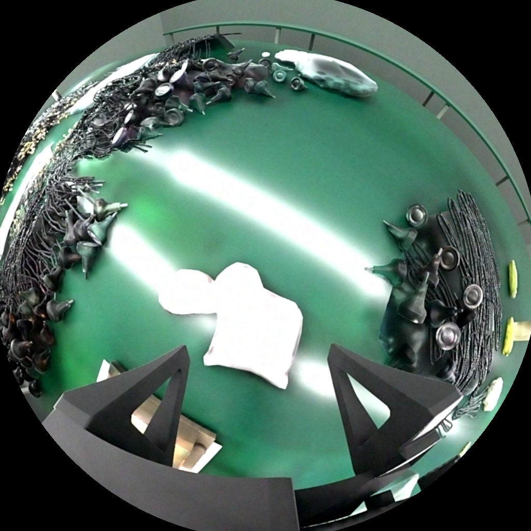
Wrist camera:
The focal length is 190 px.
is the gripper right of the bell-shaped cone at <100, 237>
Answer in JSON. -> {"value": true}
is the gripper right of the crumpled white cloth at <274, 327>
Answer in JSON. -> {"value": false}
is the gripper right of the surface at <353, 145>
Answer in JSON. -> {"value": false}
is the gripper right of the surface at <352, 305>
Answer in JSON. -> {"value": false}
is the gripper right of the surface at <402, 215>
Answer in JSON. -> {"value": false}
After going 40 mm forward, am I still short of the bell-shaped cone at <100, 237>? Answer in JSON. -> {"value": true}
